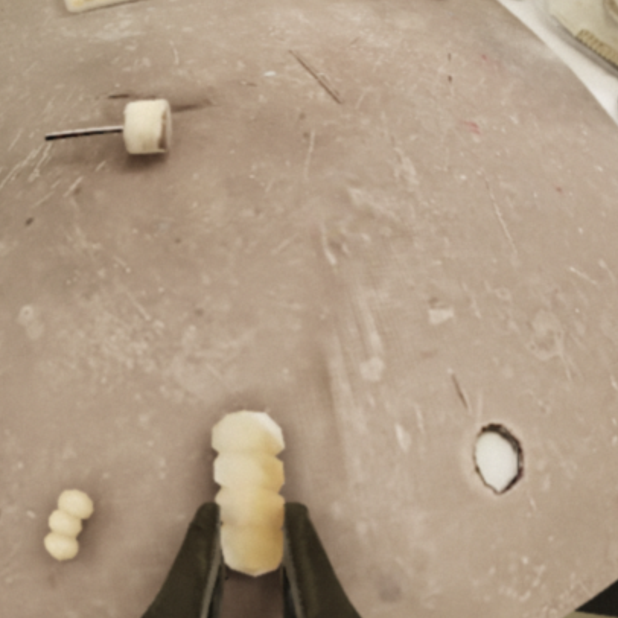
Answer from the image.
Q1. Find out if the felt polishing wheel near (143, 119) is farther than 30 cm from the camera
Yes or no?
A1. no

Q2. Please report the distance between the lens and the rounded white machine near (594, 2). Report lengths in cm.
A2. Around 25.6 cm.

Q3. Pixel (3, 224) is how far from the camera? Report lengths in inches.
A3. I'd estimate 5.2 in.

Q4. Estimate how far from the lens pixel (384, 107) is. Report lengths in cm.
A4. 18.6 cm or so.

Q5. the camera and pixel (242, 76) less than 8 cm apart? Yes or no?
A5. no

